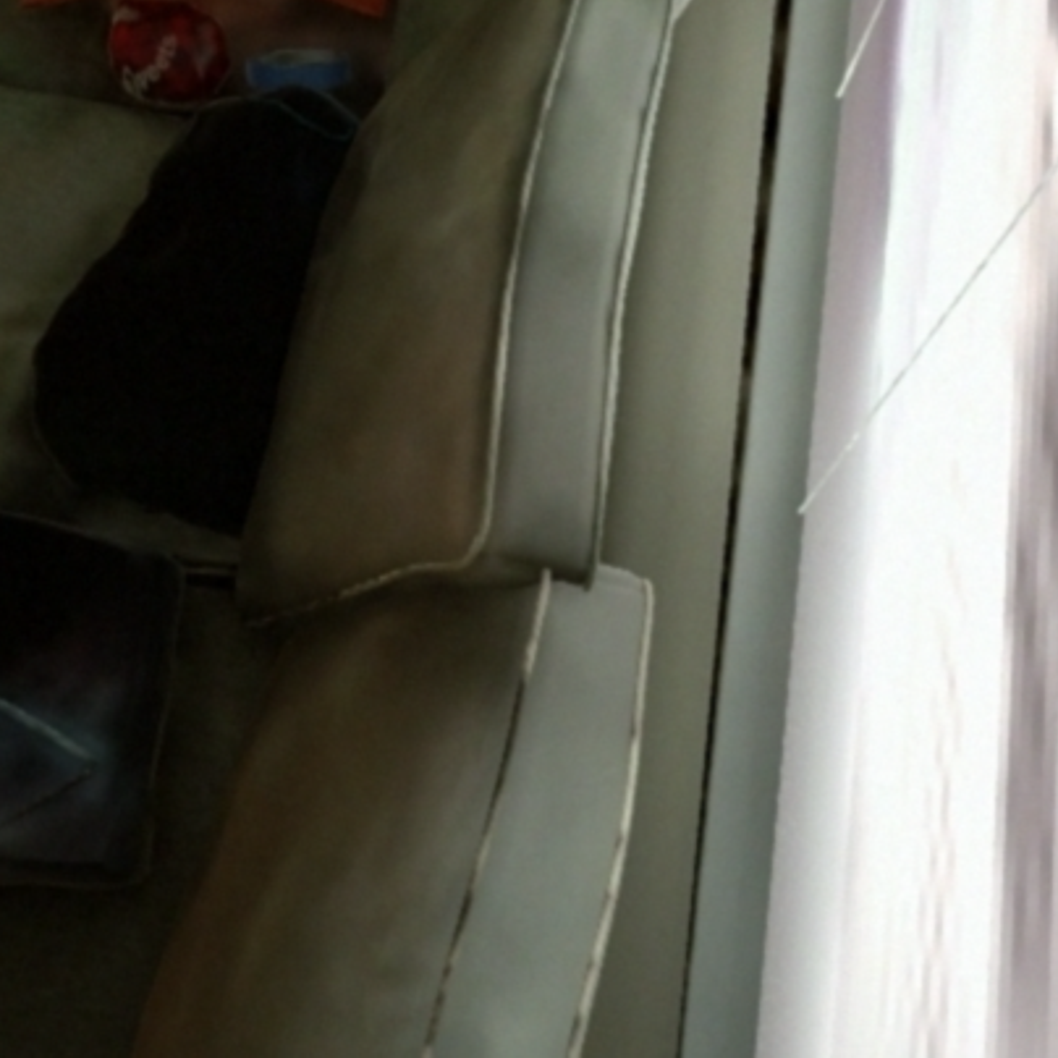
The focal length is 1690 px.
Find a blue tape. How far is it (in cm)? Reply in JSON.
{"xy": [326, 74], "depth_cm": 175.8}
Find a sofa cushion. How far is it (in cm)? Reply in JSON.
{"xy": [511, 386], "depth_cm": 125.7}
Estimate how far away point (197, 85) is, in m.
1.76
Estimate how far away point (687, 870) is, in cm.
137.2
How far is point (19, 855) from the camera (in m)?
1.33
